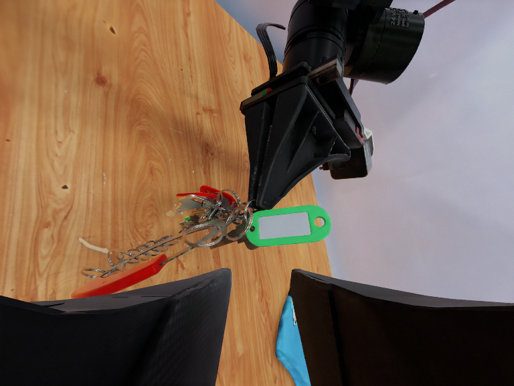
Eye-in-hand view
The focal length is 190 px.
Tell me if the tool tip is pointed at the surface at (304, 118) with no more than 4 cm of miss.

No.

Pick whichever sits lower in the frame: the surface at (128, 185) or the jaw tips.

The jaw tips.

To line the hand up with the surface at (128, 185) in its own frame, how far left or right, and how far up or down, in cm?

16.6 cm left; 3.1 cm down.

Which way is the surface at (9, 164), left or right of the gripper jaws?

Left.

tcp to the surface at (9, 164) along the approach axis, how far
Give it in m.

0.105 m.

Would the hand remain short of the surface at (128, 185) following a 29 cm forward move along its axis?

No.

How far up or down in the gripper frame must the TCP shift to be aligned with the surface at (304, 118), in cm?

5.5 cm up.

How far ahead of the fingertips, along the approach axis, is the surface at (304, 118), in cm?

8.3 cm.

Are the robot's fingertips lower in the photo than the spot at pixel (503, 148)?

Yes.

